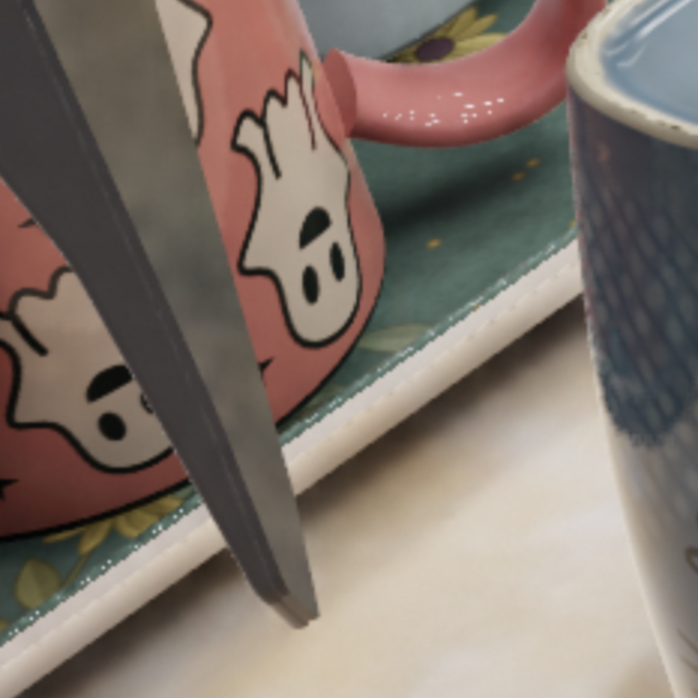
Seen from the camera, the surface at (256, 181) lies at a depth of 66 centimeters.
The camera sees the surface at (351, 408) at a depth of 66 centimeters.
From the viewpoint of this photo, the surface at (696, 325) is 56 centimeters away.
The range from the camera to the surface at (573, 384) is 68 centimeters.
